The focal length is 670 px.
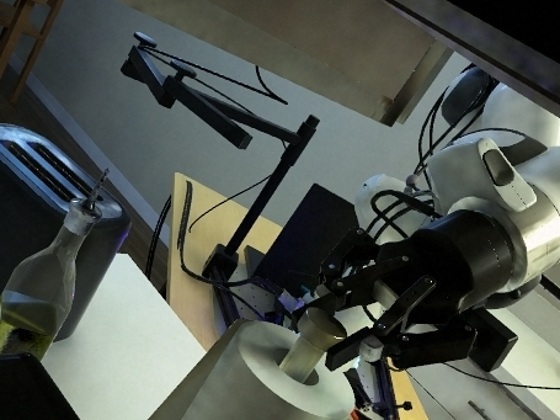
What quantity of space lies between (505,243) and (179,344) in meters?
0.613

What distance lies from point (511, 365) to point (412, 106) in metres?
1.592

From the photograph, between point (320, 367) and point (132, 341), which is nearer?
point (320, 367)

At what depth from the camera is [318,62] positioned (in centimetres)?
41.6

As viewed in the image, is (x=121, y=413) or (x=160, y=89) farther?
(x=160, y=89)

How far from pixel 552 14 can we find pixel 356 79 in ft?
1.026

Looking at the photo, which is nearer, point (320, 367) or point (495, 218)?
point (320, 367)

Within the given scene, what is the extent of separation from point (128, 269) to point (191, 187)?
80.3cm

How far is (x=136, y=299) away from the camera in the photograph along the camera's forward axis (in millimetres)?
1059

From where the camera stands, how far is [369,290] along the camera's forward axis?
528mm

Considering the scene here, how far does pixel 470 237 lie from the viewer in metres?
0.529

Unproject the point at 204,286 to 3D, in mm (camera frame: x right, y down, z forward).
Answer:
(-166, 169, 1476)

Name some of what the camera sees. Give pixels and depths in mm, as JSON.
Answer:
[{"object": "paper towel roll", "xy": [321, 329], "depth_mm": 473}, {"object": "glass olive oil bottle", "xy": [42, 312], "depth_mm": 631}]

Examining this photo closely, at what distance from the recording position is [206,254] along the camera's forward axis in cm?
162.5

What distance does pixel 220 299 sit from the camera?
142.0 cm

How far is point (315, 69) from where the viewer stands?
1.374 feet

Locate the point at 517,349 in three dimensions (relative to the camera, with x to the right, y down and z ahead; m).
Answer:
(0.737, 0.433, 2.111)

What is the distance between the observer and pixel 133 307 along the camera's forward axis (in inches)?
40.78
